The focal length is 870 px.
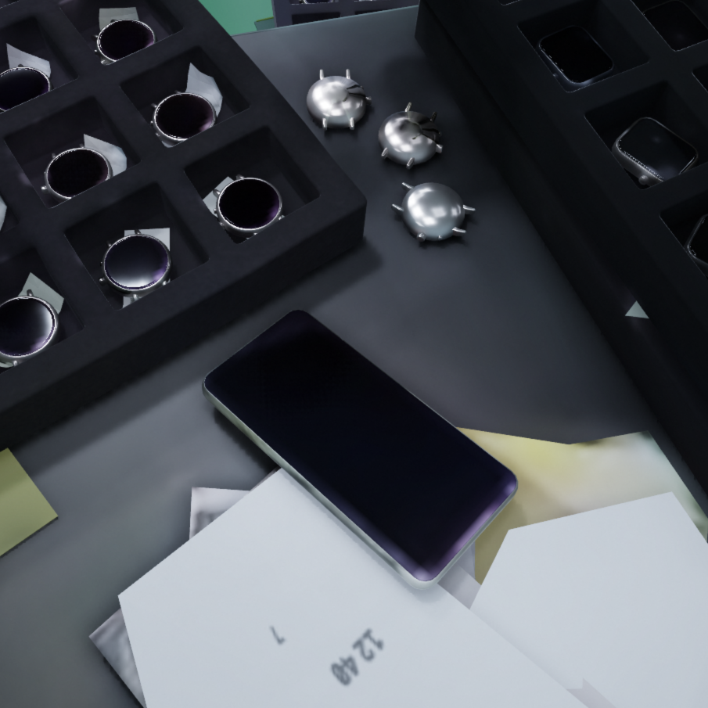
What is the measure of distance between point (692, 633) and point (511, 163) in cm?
29.0

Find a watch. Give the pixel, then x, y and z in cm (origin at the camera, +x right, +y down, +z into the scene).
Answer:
(39,320), at (-17.4, -1.9, 48.2)

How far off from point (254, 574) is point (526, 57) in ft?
1.09

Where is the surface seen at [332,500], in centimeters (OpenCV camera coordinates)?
(-1.1, 7.3, 43.8)

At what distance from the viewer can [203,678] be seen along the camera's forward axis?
1.342ft

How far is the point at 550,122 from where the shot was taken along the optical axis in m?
0.50

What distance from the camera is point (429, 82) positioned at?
0.60m

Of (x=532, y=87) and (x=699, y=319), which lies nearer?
(x=699, y=319)

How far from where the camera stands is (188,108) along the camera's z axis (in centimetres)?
54.8

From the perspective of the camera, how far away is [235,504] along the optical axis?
450mm

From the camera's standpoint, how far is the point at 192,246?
0.51 m

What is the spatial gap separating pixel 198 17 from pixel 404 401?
0.29m

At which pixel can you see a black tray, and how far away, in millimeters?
(616,303), 494 millimeters

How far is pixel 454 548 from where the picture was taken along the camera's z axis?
1.409 ft

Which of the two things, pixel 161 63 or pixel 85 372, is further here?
pixel 161 63

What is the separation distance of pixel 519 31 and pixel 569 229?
12.4 centimetres

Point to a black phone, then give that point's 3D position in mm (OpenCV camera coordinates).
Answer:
(436,501), at (42, 75, 443)

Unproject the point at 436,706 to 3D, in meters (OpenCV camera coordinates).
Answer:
(0.038, 0.163, 0.408)

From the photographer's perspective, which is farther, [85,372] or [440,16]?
[440,16]

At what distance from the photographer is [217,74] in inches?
21.70
